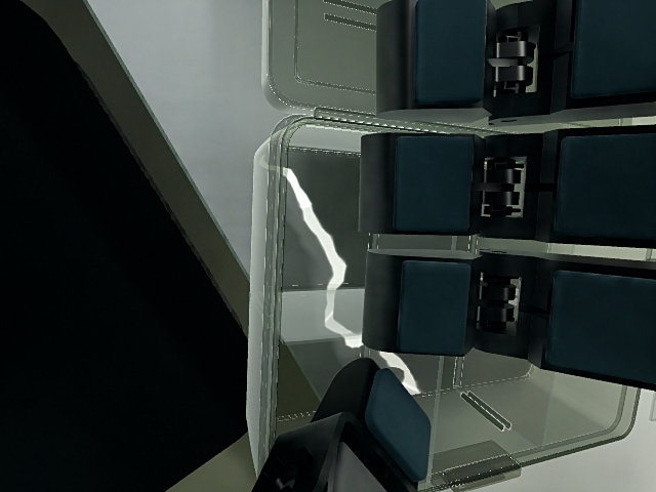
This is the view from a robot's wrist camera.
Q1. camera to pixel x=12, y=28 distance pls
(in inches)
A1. It's roughly 14.8 inches from the lens.

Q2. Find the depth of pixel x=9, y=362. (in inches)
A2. Depth: 16.5 inches.

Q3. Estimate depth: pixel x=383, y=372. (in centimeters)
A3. It's roughly 10.1 centimeters from the lens.

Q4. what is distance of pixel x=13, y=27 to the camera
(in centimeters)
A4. Pixel x=13, y=27 sits about 37.7 centimeters away.

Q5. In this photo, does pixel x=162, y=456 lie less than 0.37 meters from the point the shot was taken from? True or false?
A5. false

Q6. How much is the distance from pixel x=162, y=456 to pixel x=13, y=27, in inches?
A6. approx 19.0 inches

